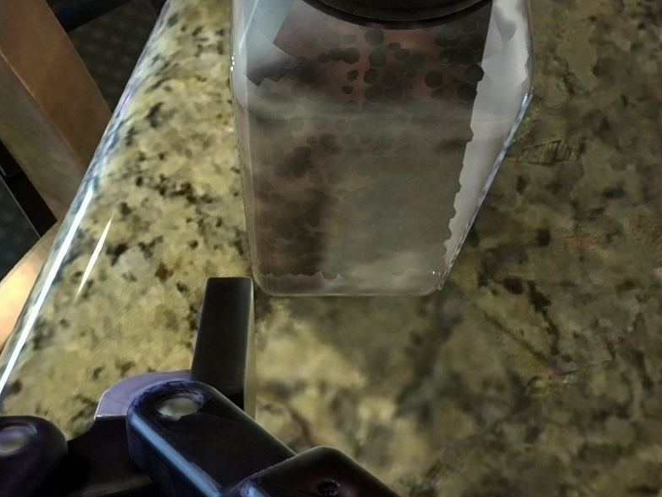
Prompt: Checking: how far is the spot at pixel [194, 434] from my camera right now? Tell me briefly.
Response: It's 4.2in away.

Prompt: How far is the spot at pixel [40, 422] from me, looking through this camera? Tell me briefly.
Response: That's 4.3in.

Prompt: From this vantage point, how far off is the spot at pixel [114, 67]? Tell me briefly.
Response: Roughly 54.2in from the viewpoint.

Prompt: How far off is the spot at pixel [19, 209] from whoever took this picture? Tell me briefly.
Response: 51.1in or so.

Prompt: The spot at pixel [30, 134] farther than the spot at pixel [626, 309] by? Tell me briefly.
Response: That's about 6.2in.

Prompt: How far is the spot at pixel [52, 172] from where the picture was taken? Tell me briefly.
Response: Roughly 18.6in.

